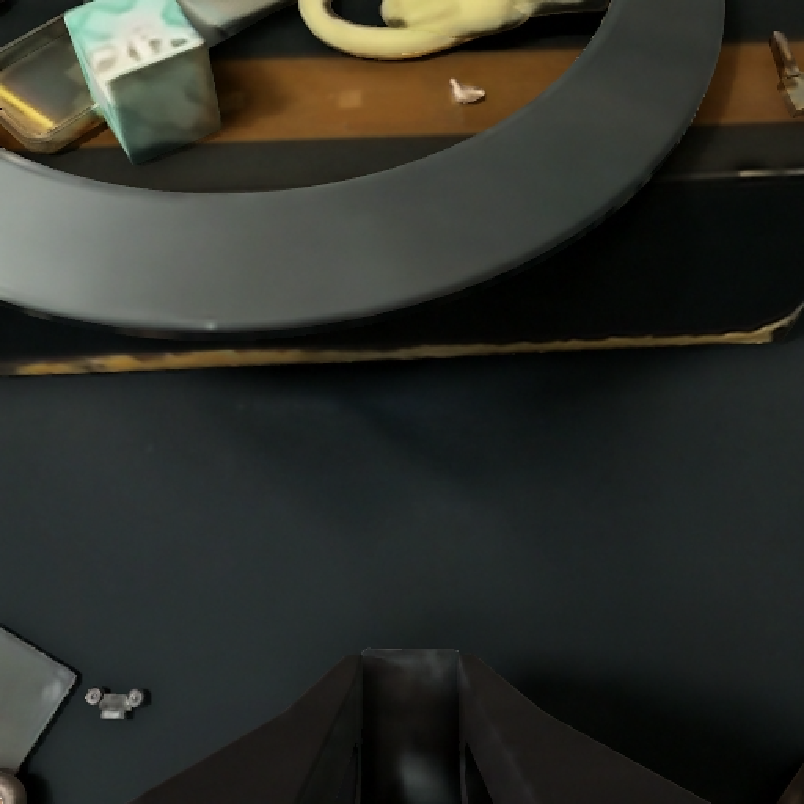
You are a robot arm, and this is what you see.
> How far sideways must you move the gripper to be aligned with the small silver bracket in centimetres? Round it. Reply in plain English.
It comes to 7 centimetres to the left.
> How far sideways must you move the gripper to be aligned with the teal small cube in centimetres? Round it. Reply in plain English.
It comes to 5 centimetres to the left.
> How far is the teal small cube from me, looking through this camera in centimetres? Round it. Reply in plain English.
That's 13 centimetres.
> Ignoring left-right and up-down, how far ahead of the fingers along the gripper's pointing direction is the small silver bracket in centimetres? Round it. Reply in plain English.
4 centimetres.
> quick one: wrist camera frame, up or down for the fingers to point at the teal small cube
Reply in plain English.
Move up in the image.
